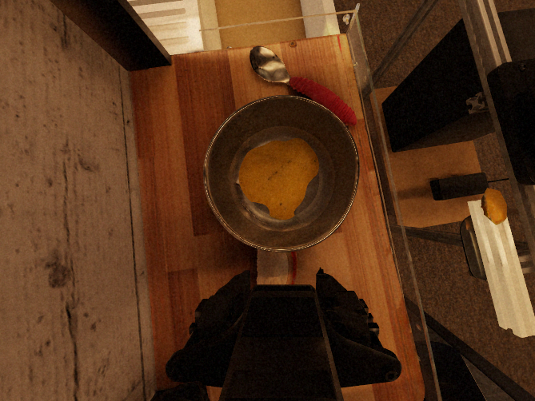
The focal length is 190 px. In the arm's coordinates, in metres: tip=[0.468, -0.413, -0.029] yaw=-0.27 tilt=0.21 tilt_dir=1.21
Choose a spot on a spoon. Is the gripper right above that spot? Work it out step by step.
Spoon: pixel (277, 72)
Going straight down, the gripper lands at: (283, 274)
Error right in the picture ≈ -0.007 m
Error up in the picture ≈ 0.205 m
Picture right, in the arm's axes = (cos(yaw), sin(yaw)) = (cos(-0.27), sin(-0.27)) = (0.964, -0.267)
Picture up, in the arm's axes = (-sin(yaw), cos(yaw)) = (0.267, 0.964)
Move = error right × picture right + error up × picture up = -0.007 × (0.964, -0.267) + 0.205 × (0.267, 0.964) = (0.048, 0.199) m
Goal = tip + move = (0.468, -0.413) + (0.048, 0.199) = (0.516, -0.214) m
Length of the move = √(0.048² + 0.199²) = 0.205 m
Lined up (within 0.02 m)? 0.205 ≥ 0.02, so no
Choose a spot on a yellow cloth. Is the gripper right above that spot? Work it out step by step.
Yellow cloth: pixel (285, 187)
Going straight down, the gripper lands at: (283, 274)
Error right in the picture ≈ 0.003 m
Error up in the picture ≈ 0.076 m
Picture right, in the arm's axes = (cos(yaw), sin(yaw)) = (cos(-0.27), sin(-0.27)) = (0.964, -0.267)
Picture up, in the arm's axes = (-sin(yaw), cos(yaw)) = (0.267, 0.964)
Move = error right × picture right + error up × picture up = 0.003 × (0.964, -0.267) + 0.076 × (0.267, 0.964) = (0.023, 0.072) m
Goal = tip + move = (0.468, -0.413) + (0.023, 0.072) = (0.491, -0.341) m
Length of the move = √(0.023² + 0.072²) = 0.076 m
Lined up (within 0.02 m)? 0.076 ≥ 0.02, so no
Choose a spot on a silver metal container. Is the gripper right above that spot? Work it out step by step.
Silver metal container: pixel (343, 175)
Going straight down, the gripper lands at: (283, 274)
Error right in the picture ≈ 0.051 m
Error up in the picture ≈ 0.083 m
Picture right, in the arm's axes = (cos(yaw), sin(yaw)) = (cos(-0.27), sin(-0.27)) = (0.964, -0.267)
Picture up, in the arm's axes = (-sin(yaw), cos(yaw)) = (0.267, 0.964)
Move = error right × picture right + error up × picture up = 0.051 × (0.964, -0.267) + 0.083 × (0.267, 0.964) = (0.071, 0.066) m
Goal = tip + move = (0.468, -0.413) + (0.071, 0.066) = (0.539, -0.347) m
Length of the move = √(0.071² + 0.066²) = 0.097 m
Lined up (within 0.02 m)? 0.097 ≥ 0.02, so no
